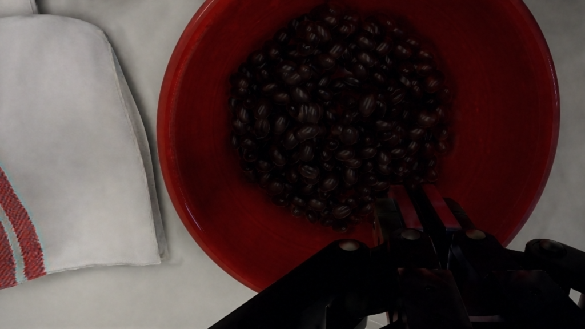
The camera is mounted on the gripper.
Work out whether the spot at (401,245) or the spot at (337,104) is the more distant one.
the spot at (337,104)
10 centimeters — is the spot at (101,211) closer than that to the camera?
no
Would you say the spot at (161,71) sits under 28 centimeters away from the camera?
yes
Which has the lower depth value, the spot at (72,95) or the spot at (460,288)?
the spot at (460,288)
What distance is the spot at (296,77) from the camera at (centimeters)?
19.7 centimeters
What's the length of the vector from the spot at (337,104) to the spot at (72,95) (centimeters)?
12.9 centimeters
